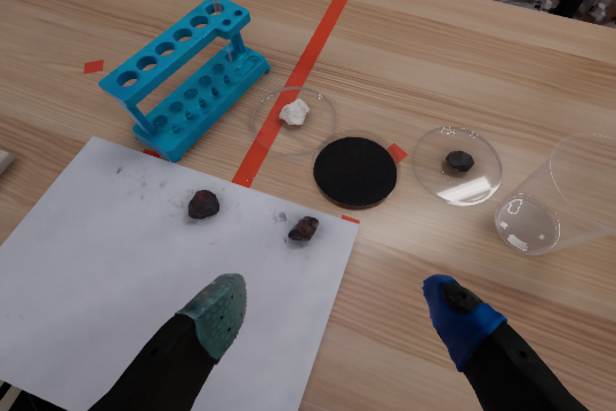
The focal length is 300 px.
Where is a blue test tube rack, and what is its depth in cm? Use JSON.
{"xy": [197, 104], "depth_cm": 31.8}
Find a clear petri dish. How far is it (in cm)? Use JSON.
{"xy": [431, 157], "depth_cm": 31.6}
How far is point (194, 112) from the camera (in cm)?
31.4
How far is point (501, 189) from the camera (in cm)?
30.4
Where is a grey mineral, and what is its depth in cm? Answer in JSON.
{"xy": [460, 158], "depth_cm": 29.8}
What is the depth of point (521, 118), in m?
0.342
